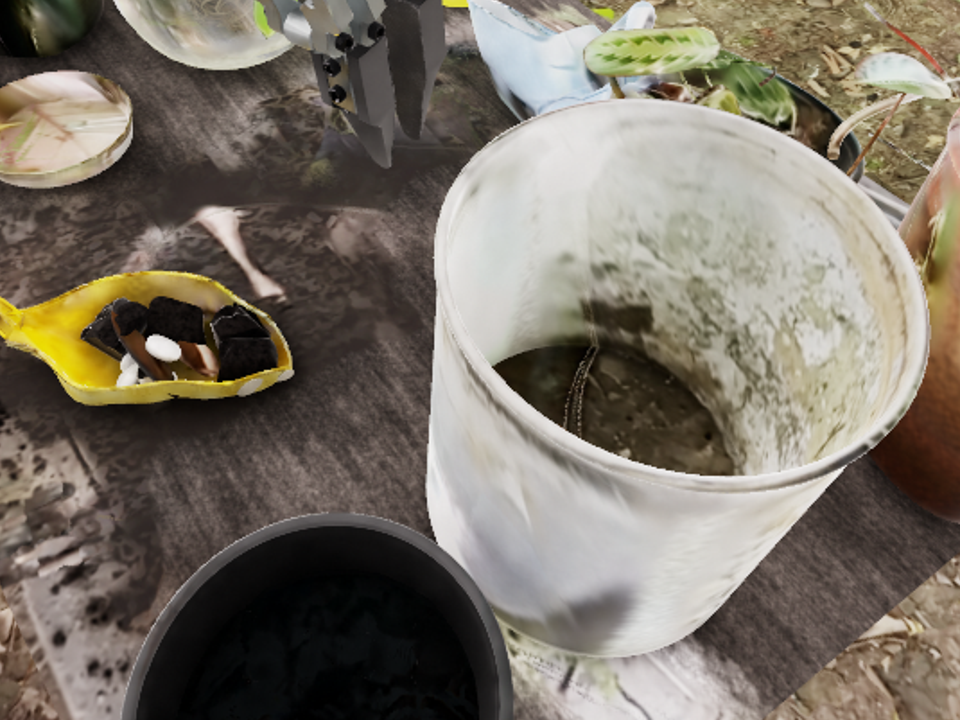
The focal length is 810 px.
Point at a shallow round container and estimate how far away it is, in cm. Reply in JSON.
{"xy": [15, 122], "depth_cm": 60.7}
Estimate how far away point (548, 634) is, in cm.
38.8
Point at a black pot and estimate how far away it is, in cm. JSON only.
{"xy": [338, 544], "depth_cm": 35.6}
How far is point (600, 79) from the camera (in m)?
0.62
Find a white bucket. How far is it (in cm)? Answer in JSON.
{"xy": [756, 291], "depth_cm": 40.2}
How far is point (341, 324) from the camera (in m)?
0.52
